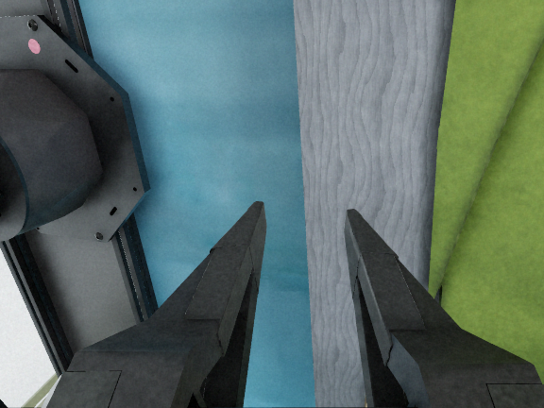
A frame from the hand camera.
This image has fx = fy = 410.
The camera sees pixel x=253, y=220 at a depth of 0.143 m.
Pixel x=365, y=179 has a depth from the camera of 0.205 m.
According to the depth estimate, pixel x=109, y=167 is 0.375 m from the camera.
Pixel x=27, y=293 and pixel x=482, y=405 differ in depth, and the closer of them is pixel x=482, y=405.
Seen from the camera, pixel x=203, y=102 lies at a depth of 0.341 m.
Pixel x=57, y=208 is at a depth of 0.359 m.
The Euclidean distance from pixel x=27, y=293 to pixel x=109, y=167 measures 0.255 m.
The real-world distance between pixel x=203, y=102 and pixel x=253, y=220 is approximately 0.222 m.
